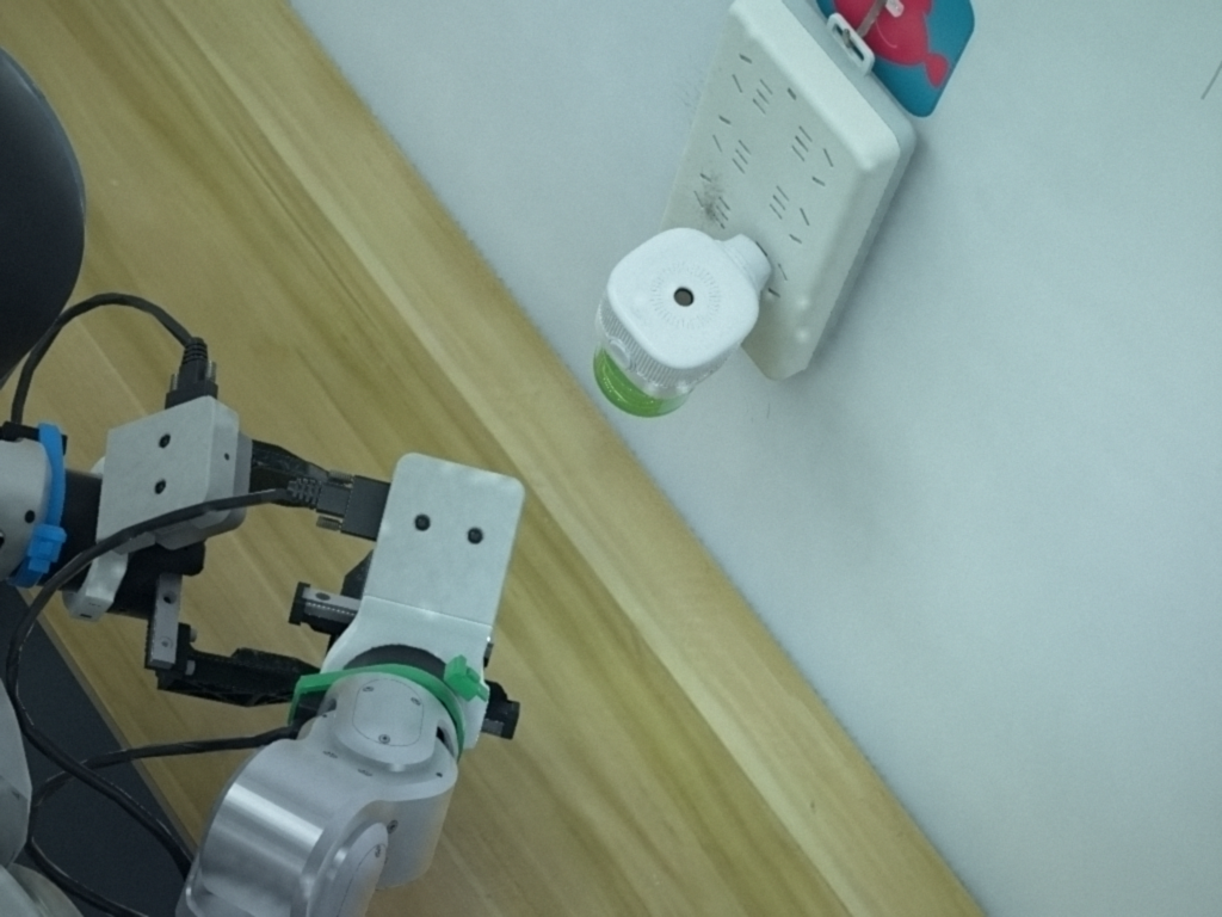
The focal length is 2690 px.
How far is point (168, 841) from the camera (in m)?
0.928
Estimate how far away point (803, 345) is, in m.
1.131
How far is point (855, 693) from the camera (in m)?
1.289
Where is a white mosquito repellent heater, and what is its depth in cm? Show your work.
Position in the image: (672, 348)
Endpoints: (618, 367), (747, 237)
Apparent span = √((747 - 618)² + (367 - 237)²) = 183 px
Real span ≈ 7.5 cm
Distance = focal length × real span / apparent span = 2690 × 7.5 / 183 = 110.2 cm
